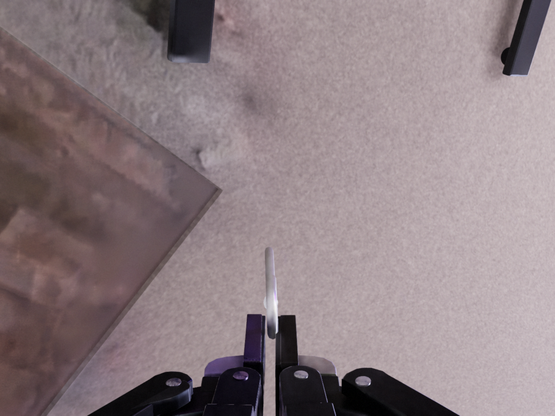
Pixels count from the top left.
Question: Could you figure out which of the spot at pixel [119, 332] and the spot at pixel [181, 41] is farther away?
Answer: the spot at pixel [119, 332]

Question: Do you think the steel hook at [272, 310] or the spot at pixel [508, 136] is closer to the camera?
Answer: the steel hook at [272, 310]

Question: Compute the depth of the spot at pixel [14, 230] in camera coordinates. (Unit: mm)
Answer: 1089 mm

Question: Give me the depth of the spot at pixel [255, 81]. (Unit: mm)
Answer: 1211 mm

